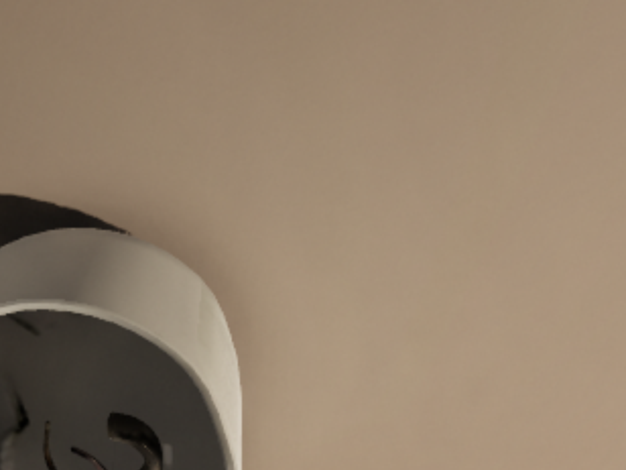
depth of the surface at x=94, y=249 = 0.086 m
camera-to-surface at x=206, y=328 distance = 0.090 m
the surface at x=147, y=253 range from camera = 0.090 m
depth at the surface at x=173, y=273 = 0.091 m
viewer distance to the surface at x=167, y=304 = 0.085 m
